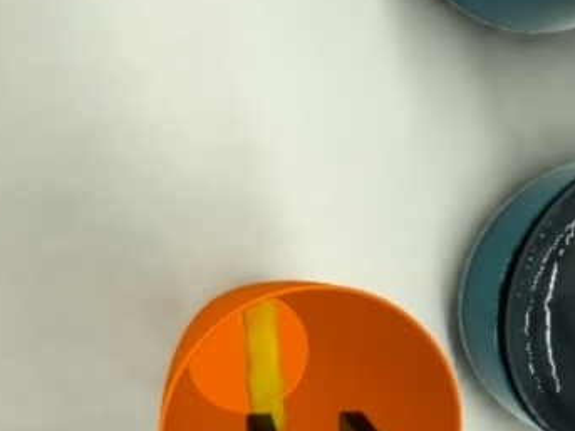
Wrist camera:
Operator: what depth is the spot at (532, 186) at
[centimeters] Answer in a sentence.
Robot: The estimated depth of the spot at (532, 186) from the camera is 23 cm.
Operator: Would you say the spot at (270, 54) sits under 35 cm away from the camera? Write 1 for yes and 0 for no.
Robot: 1
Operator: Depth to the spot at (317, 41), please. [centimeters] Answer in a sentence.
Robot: The estimated depth of the spot at (317, 41) from the camera is 22 cm.
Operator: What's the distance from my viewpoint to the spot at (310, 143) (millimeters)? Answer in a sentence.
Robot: The spot at (310, 143) appears at a camera distance of 219 mm.
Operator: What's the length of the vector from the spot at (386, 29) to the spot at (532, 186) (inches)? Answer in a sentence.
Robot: The segment joining the spot at (386, 29) and the spot at (532, 186) has a length of 3 in.
